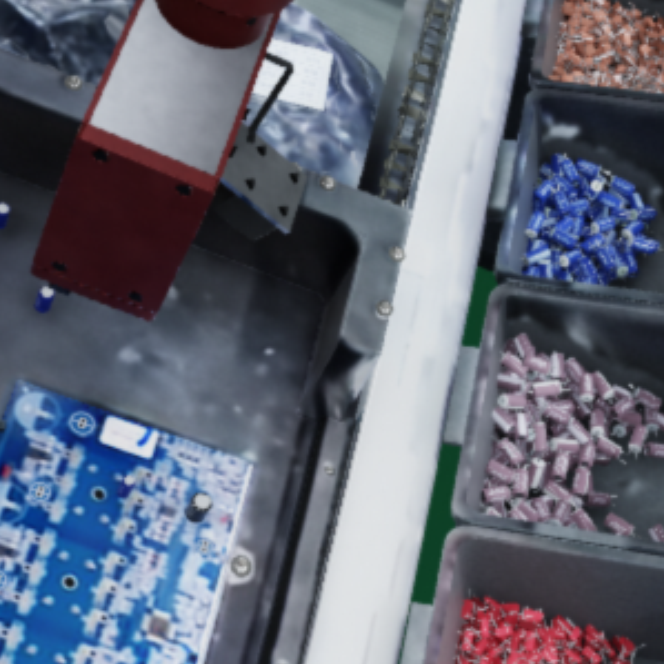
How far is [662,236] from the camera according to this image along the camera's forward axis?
2.538 feet

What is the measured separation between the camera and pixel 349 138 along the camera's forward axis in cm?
83.3

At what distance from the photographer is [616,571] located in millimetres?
605

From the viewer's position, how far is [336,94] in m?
0.843

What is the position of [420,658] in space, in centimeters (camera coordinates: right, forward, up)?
(3.2, 57.9, -11.8)

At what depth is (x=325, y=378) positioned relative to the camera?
62.3 cm

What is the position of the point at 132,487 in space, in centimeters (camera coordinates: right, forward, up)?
(-7.3, 58.7, -5.7)

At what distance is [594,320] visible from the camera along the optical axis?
26.74 inches

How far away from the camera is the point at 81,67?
801 mm

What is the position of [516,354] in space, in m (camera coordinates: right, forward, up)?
(0.080, 0.693, -0.010)

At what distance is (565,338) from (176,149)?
0.275 m

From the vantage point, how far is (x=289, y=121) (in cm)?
82.5

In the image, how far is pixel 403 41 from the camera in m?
0.841
